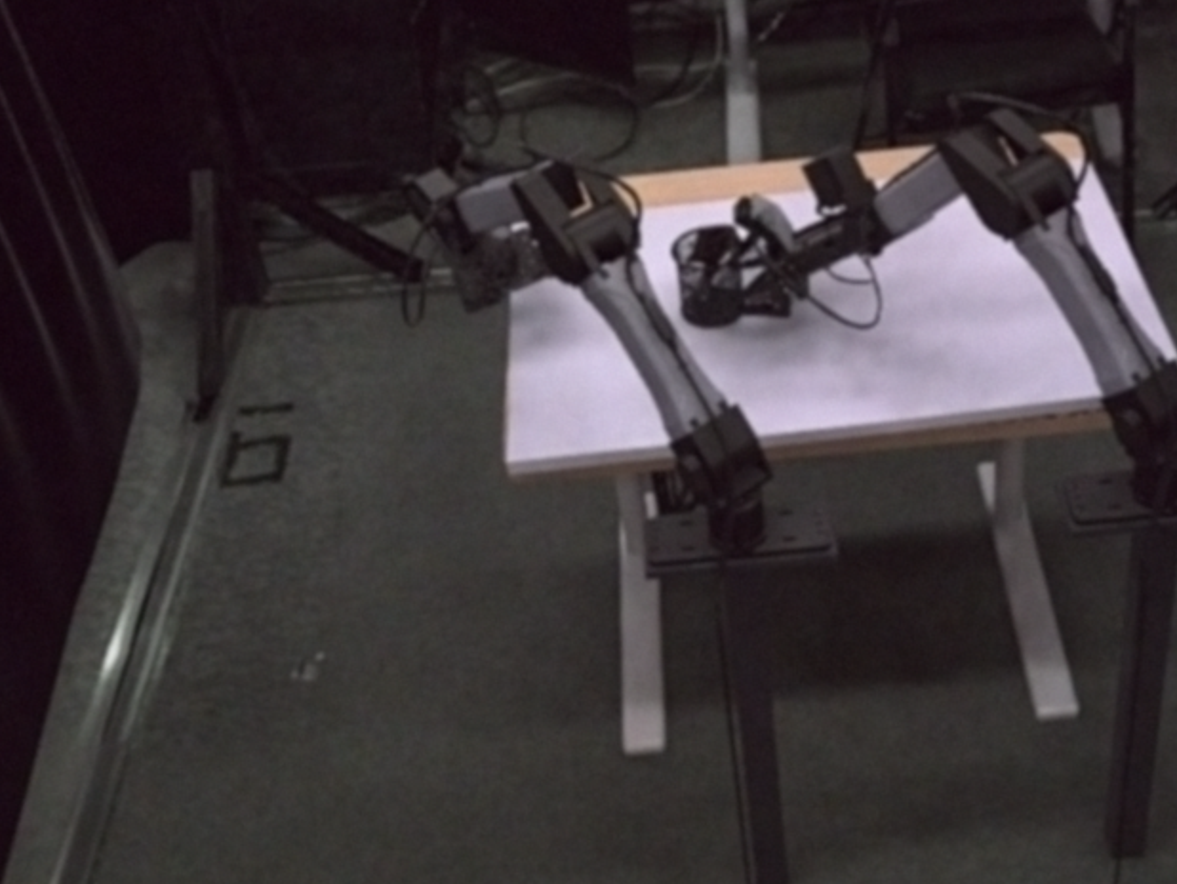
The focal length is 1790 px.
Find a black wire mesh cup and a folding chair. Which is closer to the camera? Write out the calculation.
Black wire mesh cup: pixel (715, 298), depth ~ 230.2 cm
Folding chair: pixel (1040, 35), depth ~ 313.4 cm
Compare the depths: 230.2 < 313.4
Closer to the camera: black wire mesh cup
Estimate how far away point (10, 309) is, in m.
2.598
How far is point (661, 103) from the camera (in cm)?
390.6
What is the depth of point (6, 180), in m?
2.685
